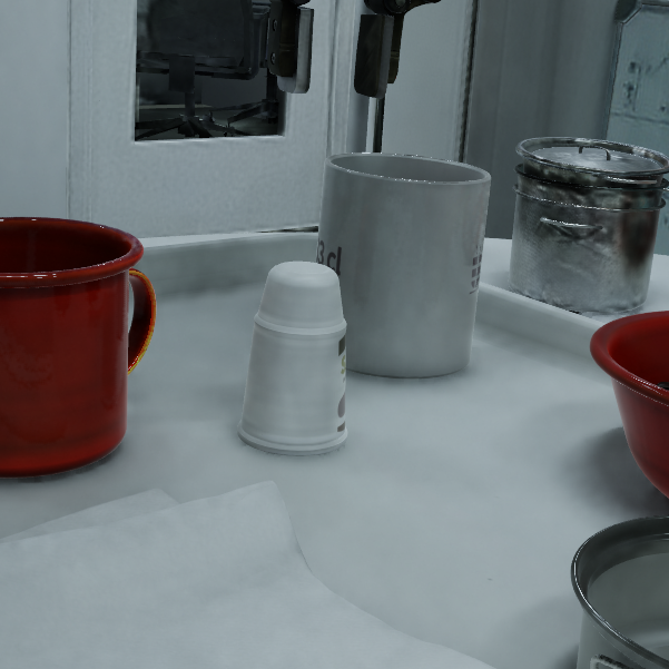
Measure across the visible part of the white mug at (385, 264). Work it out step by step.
Physical size ~ 8.0 cm
Edge pixels: (316, 258), (479, 273)
Apparent size = sqrt((479 - 316)**2 + (273 - 258)**2) = 164 px
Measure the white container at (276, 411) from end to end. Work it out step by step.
Physical size ~ 7.7 cm
Edge pixels: (292, 261), (292, 456)
Apparent size = 456 - 261 = 195 px
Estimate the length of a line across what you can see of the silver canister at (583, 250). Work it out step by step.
Physical size ~ 8.7 cm
Edge pixels: (512, 243), (653, 258)
Apparent size = sqrt((653 - 512)**2 + (258 - 243)**2) = 142 px
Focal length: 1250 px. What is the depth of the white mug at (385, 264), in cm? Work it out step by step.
Distance = focal length * physical size / apparent size = 1250 * 8.0 / 164 = 61.0 cm
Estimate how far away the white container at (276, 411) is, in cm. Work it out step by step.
Distance = focal length * physical size / apparent size = 1250 * 7.7 / 195 = 49.4 cm
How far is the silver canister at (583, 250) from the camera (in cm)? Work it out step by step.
Distance = focal length * physical size / apparent size = 1250 * 8.7 / 142 = 76.6 cm
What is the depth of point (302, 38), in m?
0.547
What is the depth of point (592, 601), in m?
0.355
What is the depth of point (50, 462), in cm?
45.1
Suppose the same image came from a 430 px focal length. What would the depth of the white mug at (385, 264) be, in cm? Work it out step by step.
Distance = focal length * physical size / apparent size = 430 * 8.0 / 164 = 21.0 cm
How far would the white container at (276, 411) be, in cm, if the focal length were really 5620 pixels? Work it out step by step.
Distance = focal length * physical size / apparent size = 5620 * 7.7 / 195 = 221.9 cm
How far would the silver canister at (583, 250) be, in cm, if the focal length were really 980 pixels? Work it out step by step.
Distance = focal length * physical size / apparent size = 980 * 8.7 / 142 = 60.0 cm
